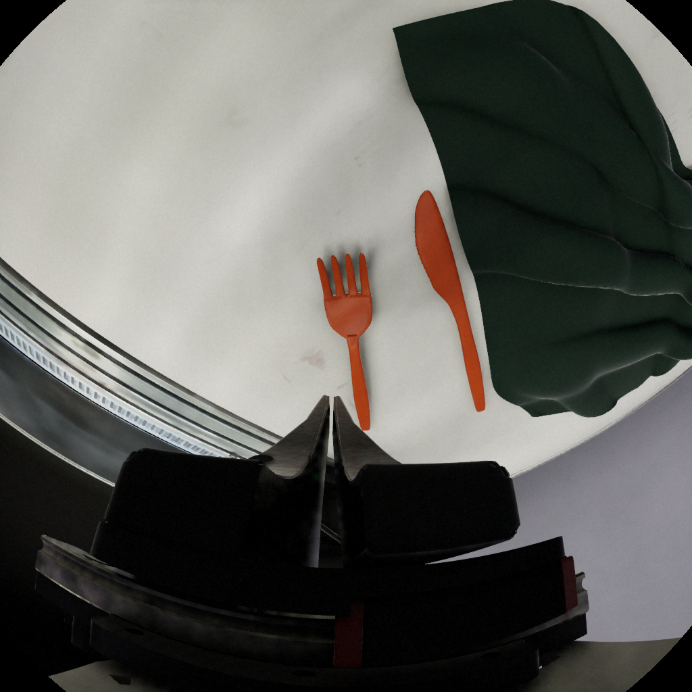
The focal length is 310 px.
tool tip to the orange fork at (340,307):
2.2 in
left or right from the fingertips to the dark green napkin at (509,132):
Right
the spot at (384,411) left-right relation to gripper:
Right
